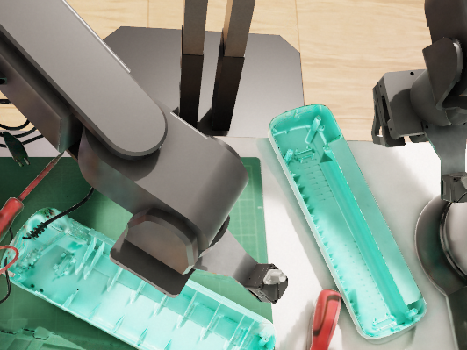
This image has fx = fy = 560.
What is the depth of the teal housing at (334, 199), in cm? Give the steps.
Physical size: about 34.3 cm
Edges: (289, 109), (399, 331)
Size in pixels = sqrt((399 - 289)^2 + (331 - 109)^2) = 248 px
Distance from the camera = focal length * physical size / size in pixels = 560 * 34.3 / 248 = 77.5 cm
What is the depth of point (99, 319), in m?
0.681
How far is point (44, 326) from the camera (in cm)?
67.3
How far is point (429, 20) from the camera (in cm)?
49.3
